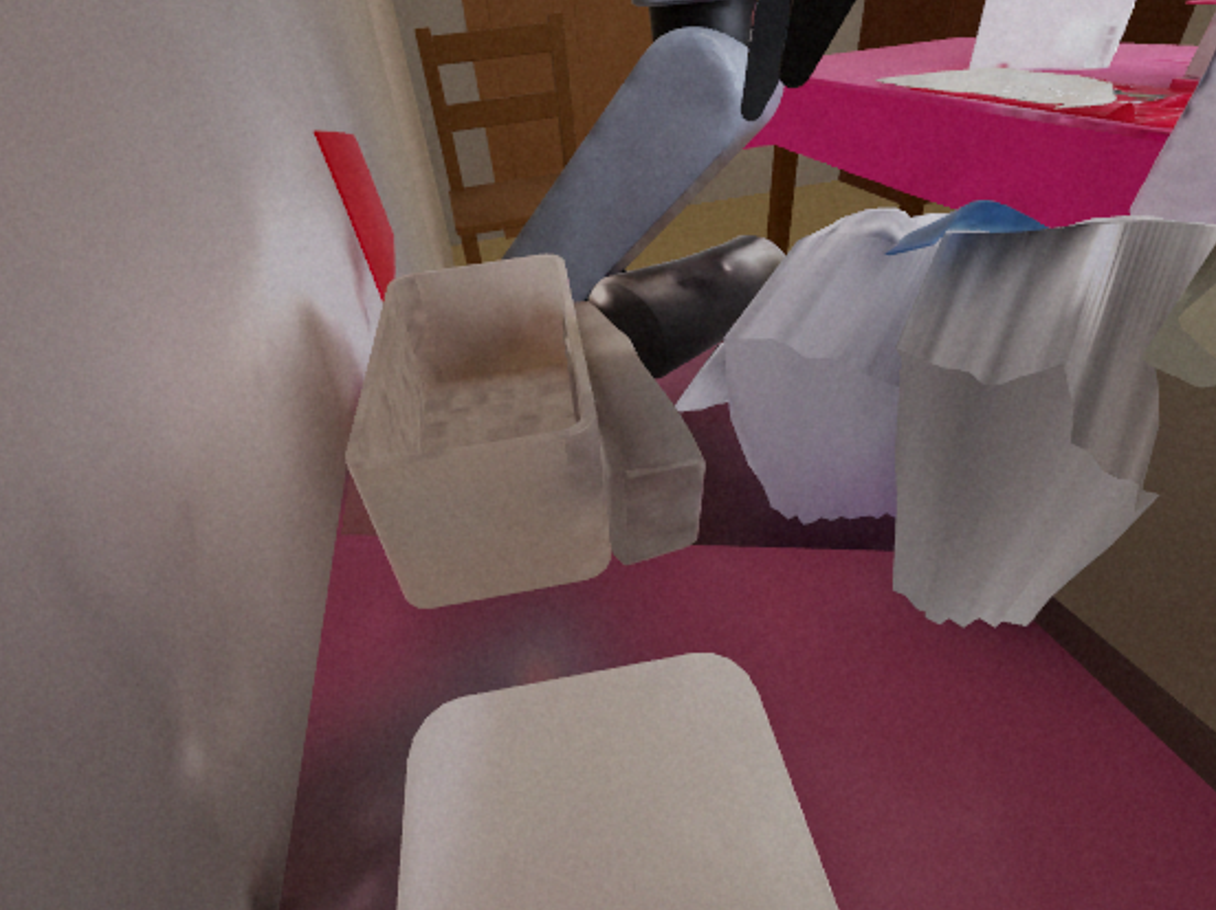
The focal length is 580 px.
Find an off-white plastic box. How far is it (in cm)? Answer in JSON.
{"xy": [445, 381], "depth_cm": 28.3}
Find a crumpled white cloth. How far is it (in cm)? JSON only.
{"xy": [1034, 475], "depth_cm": 12.0}
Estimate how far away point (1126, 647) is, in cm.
13.6
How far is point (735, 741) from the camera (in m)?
0.125
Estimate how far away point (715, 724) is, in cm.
12.8
